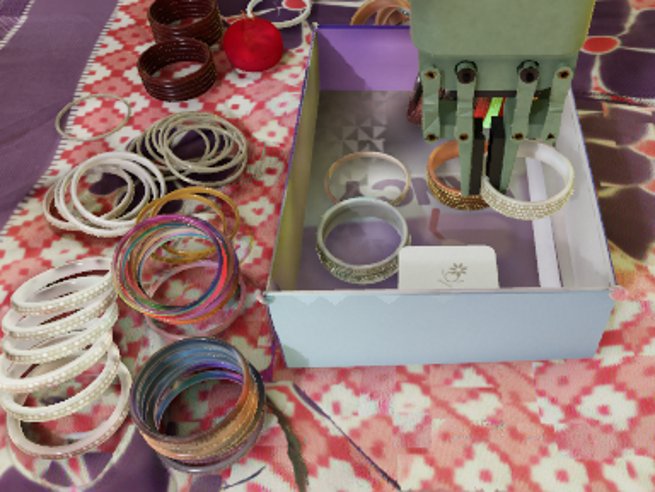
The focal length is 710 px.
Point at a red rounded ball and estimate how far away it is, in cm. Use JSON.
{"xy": [251, 48], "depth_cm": 63.4}
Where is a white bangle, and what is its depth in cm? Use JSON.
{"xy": [36, 357], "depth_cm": 42.3}
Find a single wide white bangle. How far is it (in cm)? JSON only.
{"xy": [562, 200], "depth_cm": 46.2}
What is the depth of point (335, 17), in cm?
72.6
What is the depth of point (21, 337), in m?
0.43
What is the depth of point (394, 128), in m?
0.60
